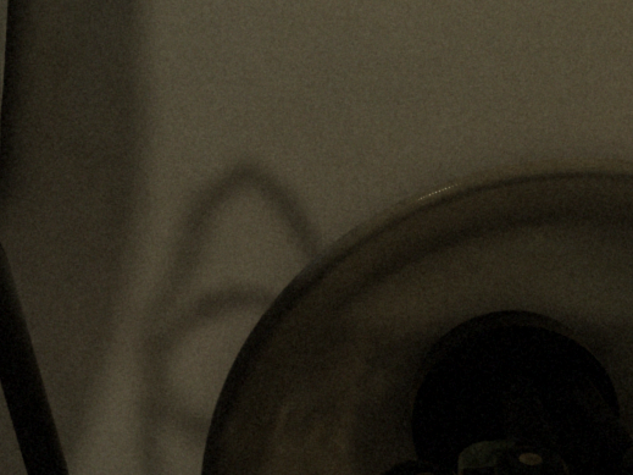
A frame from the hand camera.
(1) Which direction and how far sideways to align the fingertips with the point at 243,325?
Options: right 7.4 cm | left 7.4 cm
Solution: left 7.4 cm
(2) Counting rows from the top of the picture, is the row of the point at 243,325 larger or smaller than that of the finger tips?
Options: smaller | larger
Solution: smaller
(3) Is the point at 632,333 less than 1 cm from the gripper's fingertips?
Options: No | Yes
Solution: No
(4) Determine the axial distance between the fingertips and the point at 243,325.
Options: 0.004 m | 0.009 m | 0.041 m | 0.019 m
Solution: 0.019 m
